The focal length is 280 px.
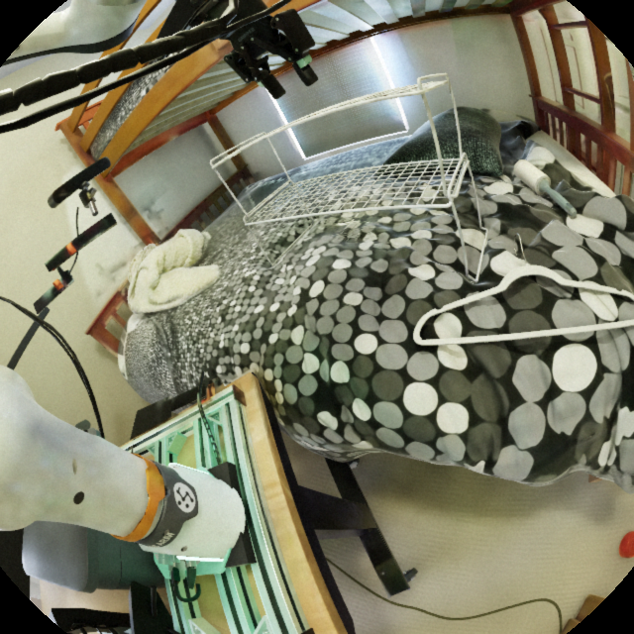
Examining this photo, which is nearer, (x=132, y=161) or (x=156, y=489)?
(x=156, y=489)

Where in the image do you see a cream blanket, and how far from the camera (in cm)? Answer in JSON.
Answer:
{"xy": [161, 274], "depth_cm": 106.4}

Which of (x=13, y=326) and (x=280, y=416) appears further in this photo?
(x=13, y=326)

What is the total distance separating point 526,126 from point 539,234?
90.6 cm

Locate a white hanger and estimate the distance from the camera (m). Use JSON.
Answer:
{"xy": [514, 276], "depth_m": 0.395}

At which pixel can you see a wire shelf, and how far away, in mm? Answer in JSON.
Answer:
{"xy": [404, 91], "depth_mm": 297}

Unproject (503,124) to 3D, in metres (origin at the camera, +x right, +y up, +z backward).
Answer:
(0.961, 0.992, -0.957)

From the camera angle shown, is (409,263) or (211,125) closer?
(409,263)

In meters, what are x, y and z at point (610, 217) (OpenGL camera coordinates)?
(0.639, 0.217, -0.331)

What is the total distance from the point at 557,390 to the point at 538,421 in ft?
0.192

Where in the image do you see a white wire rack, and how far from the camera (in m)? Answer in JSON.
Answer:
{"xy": [388, 207], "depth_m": 0.456}

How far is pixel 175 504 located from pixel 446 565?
39.12 inches

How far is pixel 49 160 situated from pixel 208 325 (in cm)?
136.3

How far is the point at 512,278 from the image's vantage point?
15.55 inches

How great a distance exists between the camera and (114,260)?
122.6cm

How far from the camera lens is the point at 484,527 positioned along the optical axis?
2.187 ft

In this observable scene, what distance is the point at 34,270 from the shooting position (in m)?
0.825

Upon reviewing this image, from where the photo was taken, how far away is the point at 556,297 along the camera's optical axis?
1.174 ft

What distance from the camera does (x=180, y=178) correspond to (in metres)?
1.565

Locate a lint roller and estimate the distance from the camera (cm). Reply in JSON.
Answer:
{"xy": [536, 181], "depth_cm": 49.2}

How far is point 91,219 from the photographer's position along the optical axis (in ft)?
3.546

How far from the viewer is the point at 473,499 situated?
2.497 ft
